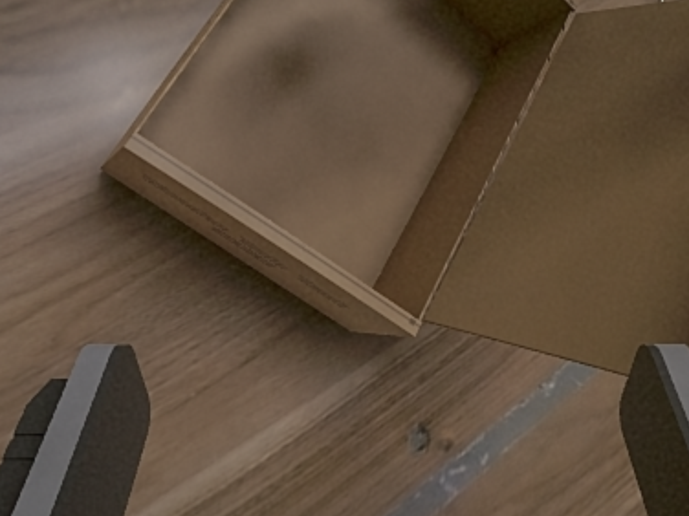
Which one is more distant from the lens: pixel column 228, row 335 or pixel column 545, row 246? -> Pixel column 228, row 335
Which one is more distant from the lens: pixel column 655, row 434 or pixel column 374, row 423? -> Pixel column 374, row 423
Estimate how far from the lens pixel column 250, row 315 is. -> Approx. 35.8 cm
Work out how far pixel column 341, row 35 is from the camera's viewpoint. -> Approx. 38.4 cm
